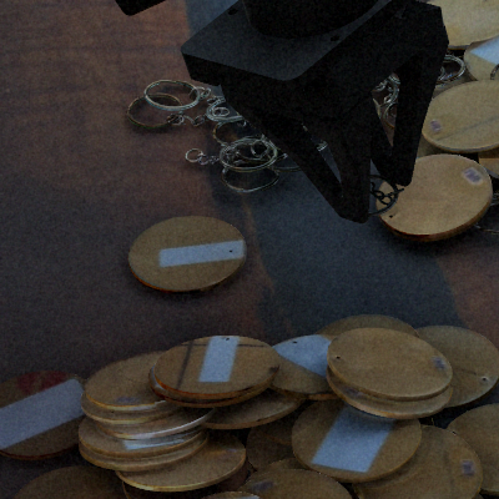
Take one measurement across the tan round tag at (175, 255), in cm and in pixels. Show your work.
Actual size ≈ 5.1 cm
Edge pixels: (128, 255), (246, 255)
Size in the image = 246 - 128 = 118 px
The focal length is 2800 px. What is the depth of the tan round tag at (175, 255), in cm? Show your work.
Depth = focal length · actual size / size in the image = 2800 · 5.1 / 118 = 121.0 cm
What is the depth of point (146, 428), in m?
1.090
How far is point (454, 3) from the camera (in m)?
1.334
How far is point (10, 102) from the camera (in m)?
1.292
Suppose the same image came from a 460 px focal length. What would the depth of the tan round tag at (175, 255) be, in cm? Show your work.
Depth = focal length · actual size / size in the image = 460 · 5.1 / 118 = 19.9 cm
